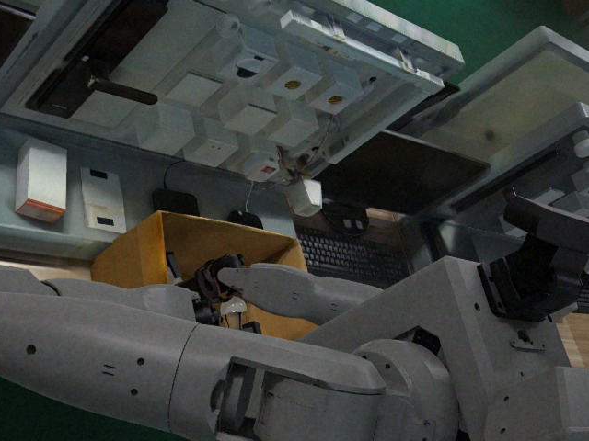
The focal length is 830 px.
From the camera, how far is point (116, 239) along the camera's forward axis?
1647 mm

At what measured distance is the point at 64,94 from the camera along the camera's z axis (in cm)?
156.7

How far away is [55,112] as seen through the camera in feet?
5.287

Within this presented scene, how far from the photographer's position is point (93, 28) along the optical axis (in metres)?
1.457

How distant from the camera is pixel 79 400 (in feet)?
2.694

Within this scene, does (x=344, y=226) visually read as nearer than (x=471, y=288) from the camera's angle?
No

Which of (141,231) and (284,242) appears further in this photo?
(284,242)

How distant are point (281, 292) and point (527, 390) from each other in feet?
2.539

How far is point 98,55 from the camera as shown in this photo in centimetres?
149.1

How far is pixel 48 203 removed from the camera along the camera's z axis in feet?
5.101

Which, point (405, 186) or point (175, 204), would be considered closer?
point (175, 204)

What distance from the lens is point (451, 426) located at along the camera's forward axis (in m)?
0.851

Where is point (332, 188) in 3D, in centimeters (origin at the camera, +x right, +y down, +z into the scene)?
(10.3, -8.5, 222.9)

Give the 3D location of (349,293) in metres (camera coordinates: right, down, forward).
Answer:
(0.101, 0.134, 1.523)

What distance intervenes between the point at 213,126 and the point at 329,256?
61.2cm

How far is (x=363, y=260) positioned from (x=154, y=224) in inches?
35.46

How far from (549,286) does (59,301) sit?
1.679 feet
